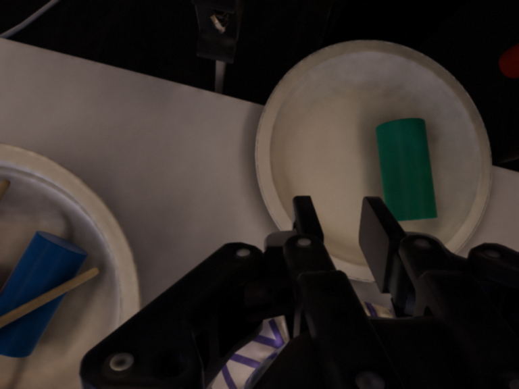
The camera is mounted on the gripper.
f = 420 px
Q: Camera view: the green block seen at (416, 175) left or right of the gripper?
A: right
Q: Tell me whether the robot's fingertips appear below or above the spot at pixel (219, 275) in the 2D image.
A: Above.
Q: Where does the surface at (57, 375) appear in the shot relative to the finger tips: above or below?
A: Below.
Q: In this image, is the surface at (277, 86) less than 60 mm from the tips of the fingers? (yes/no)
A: No.
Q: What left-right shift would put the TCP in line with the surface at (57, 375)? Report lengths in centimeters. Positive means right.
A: -14.2
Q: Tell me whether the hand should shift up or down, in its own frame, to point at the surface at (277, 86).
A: up
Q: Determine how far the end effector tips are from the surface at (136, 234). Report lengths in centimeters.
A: 13.3
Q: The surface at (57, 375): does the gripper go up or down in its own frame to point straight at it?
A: down
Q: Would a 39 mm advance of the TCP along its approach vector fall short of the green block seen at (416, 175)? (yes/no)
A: Yes.
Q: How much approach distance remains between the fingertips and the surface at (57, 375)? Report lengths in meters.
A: 0.023
